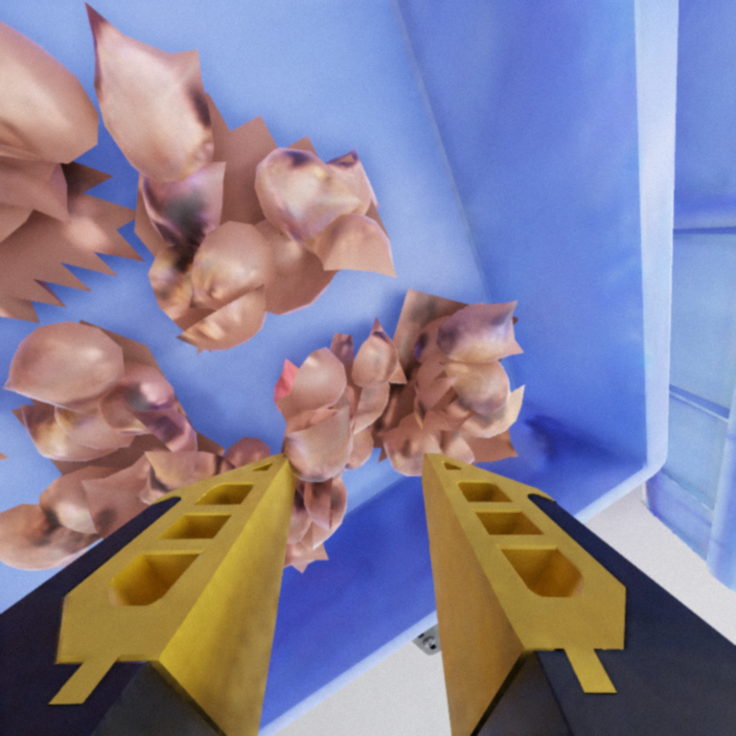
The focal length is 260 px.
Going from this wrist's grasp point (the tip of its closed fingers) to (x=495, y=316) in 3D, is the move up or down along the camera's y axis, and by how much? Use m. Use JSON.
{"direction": "up", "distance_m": 0.054}

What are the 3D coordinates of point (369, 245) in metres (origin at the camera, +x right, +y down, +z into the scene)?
(0.000, -0.037, 0.079)

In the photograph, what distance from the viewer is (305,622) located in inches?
5.67

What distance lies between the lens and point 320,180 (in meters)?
0.078

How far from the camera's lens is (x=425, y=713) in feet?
3.052

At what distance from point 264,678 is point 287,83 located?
0.182m

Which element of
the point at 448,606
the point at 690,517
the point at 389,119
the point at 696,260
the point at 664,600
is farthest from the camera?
the point at 690,517

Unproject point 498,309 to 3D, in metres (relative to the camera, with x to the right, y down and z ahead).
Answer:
(0.053, -0.024, 0.105)

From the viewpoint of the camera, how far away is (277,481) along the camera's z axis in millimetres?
75

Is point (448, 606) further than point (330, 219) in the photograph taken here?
No

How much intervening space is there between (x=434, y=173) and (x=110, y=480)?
0.185 m

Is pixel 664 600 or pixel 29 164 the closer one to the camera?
pixel 664 600

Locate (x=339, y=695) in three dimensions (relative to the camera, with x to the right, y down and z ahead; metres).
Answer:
(-0.116, 1.338, 1.065)

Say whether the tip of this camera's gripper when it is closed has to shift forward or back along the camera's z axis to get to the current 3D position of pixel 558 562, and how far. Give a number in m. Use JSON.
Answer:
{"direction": "back", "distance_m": 0.047}

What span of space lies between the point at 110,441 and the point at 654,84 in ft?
0.649

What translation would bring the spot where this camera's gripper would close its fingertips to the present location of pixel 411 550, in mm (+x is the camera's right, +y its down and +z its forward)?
(28, 68, 51)

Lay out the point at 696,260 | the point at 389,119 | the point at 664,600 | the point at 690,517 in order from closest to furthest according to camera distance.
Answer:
the point at 664,600 < the point at 389,119 < the point at 696,260 < the point at 690,517

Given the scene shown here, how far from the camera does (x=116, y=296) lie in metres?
0.104

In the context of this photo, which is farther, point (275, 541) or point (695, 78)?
point (695, 78)

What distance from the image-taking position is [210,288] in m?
0.082

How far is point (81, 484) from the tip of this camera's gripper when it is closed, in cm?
10.6

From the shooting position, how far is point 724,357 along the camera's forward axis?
15.0 centimetres

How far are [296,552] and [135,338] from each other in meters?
0.124

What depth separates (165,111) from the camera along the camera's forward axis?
0.066 meters

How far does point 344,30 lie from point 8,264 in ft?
0.463

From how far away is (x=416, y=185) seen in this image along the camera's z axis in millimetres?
118

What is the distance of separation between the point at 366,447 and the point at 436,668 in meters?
1.441
